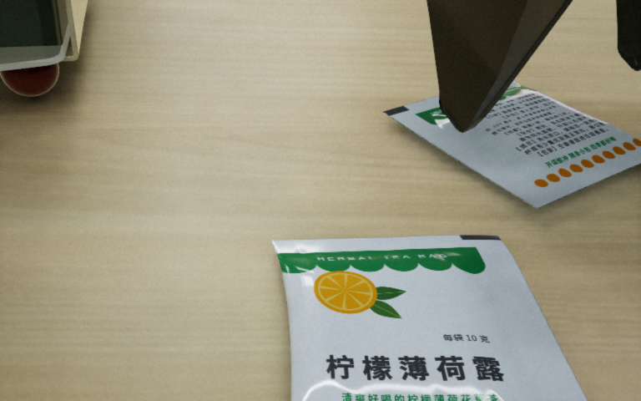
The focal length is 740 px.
- depth at the sachet at (532, 164): 10 inches
- distance from camera to the spot at pixel (528, 276): 8 inches
- measured depth of the spot at pixel (344, 240): 8 inches
- camera depth of the spot at pixel (355, 96): 12 inches
- the spot at pixel (232, 167) range from camera: 10 inches
- Distance (the spot at pixel (528, 276), the spot at pixel (566, 112)): 4 inches
- the spot at pixel (566, 112) distance from lens: 11 inches
- range to the spot at pixel (396, 261): 8 inches
